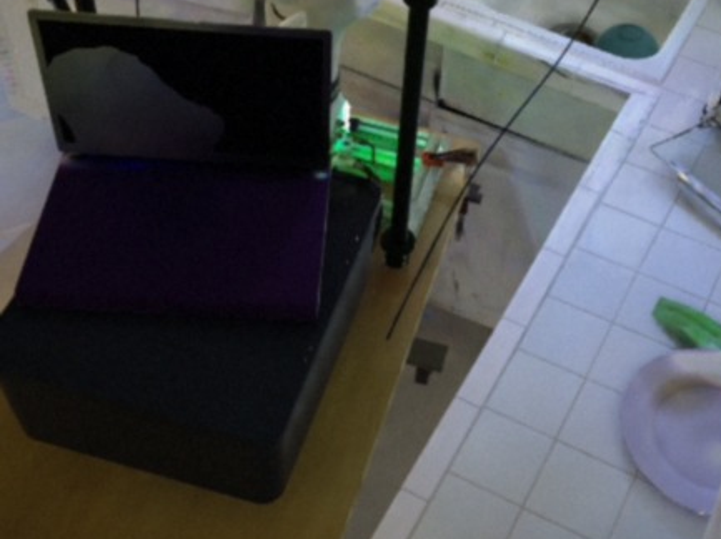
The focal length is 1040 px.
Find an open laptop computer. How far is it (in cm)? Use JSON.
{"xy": [193, 105], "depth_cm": 146.9}
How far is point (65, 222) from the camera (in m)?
1.451
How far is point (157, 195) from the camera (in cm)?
149.9
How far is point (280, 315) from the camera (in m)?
1.396
